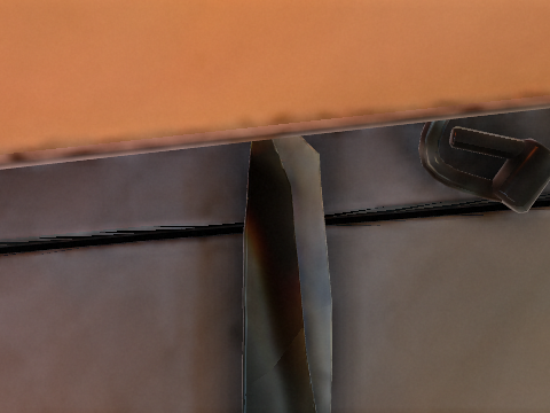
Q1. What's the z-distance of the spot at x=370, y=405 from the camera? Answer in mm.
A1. 162

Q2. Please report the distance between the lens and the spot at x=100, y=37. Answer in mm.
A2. 110

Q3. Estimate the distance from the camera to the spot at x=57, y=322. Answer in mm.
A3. 163

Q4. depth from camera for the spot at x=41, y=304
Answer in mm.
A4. 163

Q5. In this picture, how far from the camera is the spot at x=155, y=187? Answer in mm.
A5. 168

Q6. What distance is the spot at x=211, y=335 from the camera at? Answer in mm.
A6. 163

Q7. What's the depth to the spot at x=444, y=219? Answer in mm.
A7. 169

